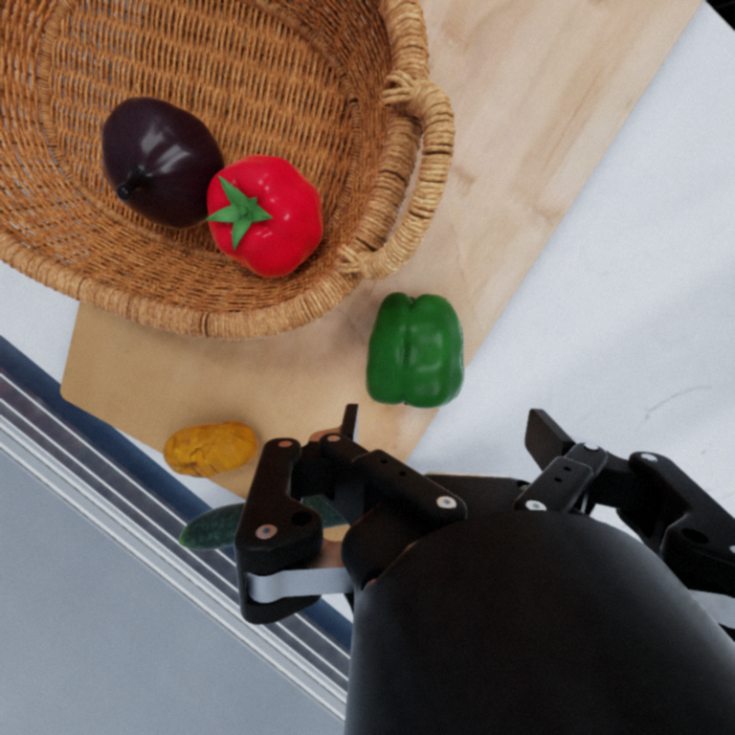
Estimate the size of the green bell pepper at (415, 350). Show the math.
Actual size ≈ 7.9 cm
Opposite edges: (413, 406), (419, 295)
Apparent size = √((419 - 413)² + (406 - 295)²) = 111 px
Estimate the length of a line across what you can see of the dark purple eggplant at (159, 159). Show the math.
Actual size ≈ 7.9 cm
Opposite edges: (140, 216), (177, 107)
Apparent size = √((177 - 140)² + (216 - 107)²) = 115 px
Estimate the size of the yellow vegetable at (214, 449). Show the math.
Actual size ≈ 8.7 cm
Opposite edges: (162, 455), (258, 444)
Apparent size = √((258 - 162)² + (455 - 444)²) = 97 px
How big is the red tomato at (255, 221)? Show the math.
Actual size ≈ 7.6 cm
Opposite edges: (224, 253), (302, 175)
Apparent size = √((302 - 224)² + (253 - 175)²) = 110 px
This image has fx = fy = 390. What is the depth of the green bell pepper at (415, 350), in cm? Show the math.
Depth = focal length · actual size / apparent size = 390 · 7.9 / 111 = 27.8 cm
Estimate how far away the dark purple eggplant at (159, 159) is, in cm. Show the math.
Depth = focal length · actual size / apparent size = 390 · 7.9 / 115 = 26.8 cm
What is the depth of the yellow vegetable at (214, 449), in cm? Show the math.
Depth = focal length · actual size / apparent size = 390 · 8.7 / 97 = 35.0 cm
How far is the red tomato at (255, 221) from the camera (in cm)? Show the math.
Depth = focal length · actual size / apparent size = 390 · 7.6 / 110 = 26.9 cm
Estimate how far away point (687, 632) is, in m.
0.055
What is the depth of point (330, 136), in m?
0.294
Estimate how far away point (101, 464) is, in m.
0.567
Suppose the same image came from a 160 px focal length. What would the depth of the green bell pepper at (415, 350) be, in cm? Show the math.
Depth = focal length · actual size / apparent size = 160 · 7.9 / 111 = 11.4 cm
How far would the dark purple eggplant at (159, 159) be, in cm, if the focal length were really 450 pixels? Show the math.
Depth = focal length · actual size / apparent size = 450 · 7.9 / 115 = 30.9 cm
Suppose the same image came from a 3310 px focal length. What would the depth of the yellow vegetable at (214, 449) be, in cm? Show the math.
Depth = focal length · actual size / apparent size = 3310 · 8.7 / 97 = 296.9 cm
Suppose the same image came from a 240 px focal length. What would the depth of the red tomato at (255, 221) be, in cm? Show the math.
Depth = focal length · actual size / apparent size = 240 · 7.6 / 110 = 16.6 cm
